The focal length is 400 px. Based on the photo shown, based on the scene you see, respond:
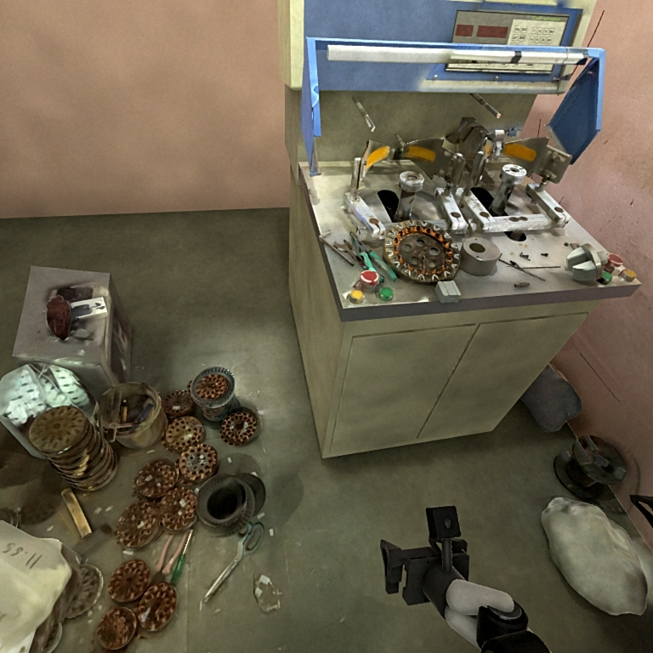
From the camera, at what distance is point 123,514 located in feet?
3.995

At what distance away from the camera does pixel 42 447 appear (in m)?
1.049

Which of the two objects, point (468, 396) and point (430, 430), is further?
point (430, 430)

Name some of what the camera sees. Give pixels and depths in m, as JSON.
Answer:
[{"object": "silver slotted cylindrical fixture", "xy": [590, 261], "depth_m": 0.849}, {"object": "reddish-brown disc", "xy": [118, 585], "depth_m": 1.089}, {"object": "lumpy sack", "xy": [604, 582], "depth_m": 1.105}, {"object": "black spool", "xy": [581, 462], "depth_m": 1.335}]

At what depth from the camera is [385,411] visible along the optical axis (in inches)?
46.26

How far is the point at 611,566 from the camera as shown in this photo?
1116 mm

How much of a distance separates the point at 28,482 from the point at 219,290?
103.2cm

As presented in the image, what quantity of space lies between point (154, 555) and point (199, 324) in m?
0.911

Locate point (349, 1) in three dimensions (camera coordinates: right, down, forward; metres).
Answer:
(0.049, -0.707, 0.870)

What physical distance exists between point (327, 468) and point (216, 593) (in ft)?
1.587

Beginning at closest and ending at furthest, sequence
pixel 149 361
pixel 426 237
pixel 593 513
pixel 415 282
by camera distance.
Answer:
1. pixel 415 282
2. pixel 426 237
3. pixel 593 513
4. pixel 149 361

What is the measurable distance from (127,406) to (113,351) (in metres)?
0.221

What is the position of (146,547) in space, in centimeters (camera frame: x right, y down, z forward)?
(-53.5, 65.6, 119.0)

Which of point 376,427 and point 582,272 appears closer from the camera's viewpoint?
point 582,272

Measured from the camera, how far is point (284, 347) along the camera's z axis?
5.674 feet

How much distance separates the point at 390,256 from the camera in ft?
2.748

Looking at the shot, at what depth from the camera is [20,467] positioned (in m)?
1.312

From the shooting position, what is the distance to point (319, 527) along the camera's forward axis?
1.264 metres
